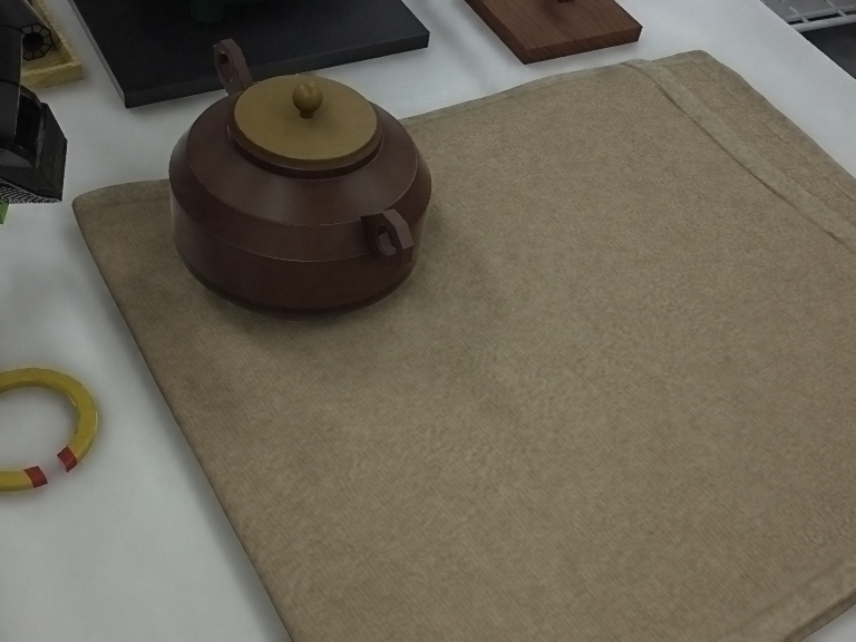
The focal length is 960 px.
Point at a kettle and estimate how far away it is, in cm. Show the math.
Pixel: (319, 215)
Edges: (252, 312), (343, 84)
Apparent span = sqrt((343 - 252)^2 + (312 - 84)^2) = 245 px
Physical span ≈ 10.7 cm
Depth = focal length * physical span / apparent span = 960 * 10.7 / 245 = 41.9 cm
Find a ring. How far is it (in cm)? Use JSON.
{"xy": [76, 448], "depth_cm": 37.7}
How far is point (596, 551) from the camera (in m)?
0.374
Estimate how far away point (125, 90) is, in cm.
51.8
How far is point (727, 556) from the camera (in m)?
0.379
